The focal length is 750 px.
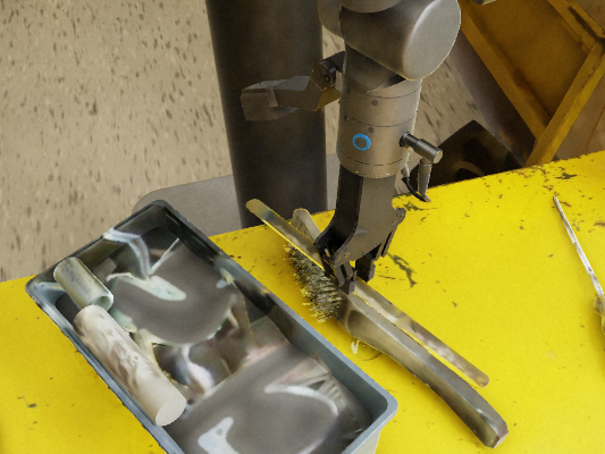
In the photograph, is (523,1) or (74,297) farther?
(523,1)

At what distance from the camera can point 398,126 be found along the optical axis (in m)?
0.53

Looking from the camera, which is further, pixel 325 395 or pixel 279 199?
pixel 279 199

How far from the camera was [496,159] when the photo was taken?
5.401 feet

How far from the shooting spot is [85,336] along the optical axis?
2.205ft

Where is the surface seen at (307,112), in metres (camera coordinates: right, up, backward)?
(0.005, 0.137, -0.897)

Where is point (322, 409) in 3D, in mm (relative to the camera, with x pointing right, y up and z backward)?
(18, -159, -653)

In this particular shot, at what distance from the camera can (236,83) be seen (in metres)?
0.86

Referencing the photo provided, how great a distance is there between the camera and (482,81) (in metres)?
1.84

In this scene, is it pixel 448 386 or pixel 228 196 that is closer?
pixel 448 386

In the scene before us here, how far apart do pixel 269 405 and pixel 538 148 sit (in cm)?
81.8

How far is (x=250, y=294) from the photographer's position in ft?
2.37

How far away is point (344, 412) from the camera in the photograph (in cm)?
64.7

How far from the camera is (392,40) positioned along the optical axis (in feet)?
1.54

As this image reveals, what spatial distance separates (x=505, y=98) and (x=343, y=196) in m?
1.23

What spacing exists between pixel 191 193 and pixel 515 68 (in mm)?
637

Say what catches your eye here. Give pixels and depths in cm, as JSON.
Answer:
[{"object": "short mottled cylinder", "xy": [69, 278], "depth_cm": 71.1}, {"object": "long metal strip", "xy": [462, 369], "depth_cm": 61.8}, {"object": "pale mottled cylinder", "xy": [133, 376], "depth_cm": 63.4}]

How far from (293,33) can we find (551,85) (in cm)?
64.0
